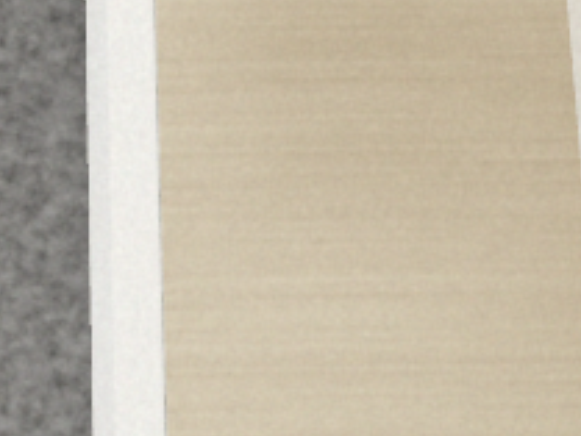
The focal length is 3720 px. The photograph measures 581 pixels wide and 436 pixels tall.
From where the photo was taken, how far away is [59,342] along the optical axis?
143.1 cm

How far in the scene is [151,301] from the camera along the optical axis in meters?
0.911

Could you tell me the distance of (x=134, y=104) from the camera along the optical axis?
36.79 inches

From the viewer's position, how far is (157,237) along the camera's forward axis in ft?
3.013
